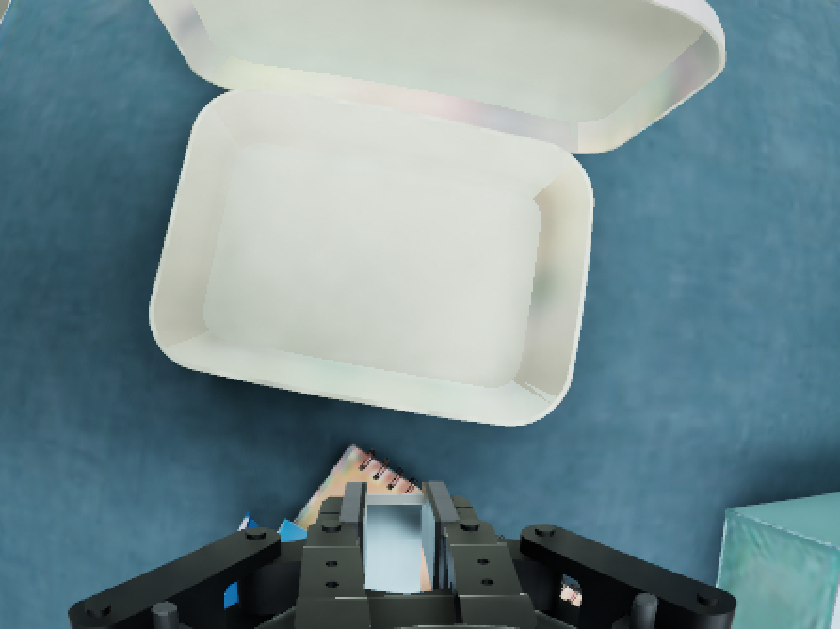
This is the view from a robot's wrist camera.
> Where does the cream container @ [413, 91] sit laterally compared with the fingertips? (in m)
About 0.011m to the right, I think.
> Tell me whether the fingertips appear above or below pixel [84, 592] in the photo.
In the photo, the fingertips are above pixel [84, 592].
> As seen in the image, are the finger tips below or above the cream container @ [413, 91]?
In the image, the finger tips are below the cream container @ [413, 91].
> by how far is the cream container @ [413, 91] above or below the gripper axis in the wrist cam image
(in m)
Go 0.159m up.
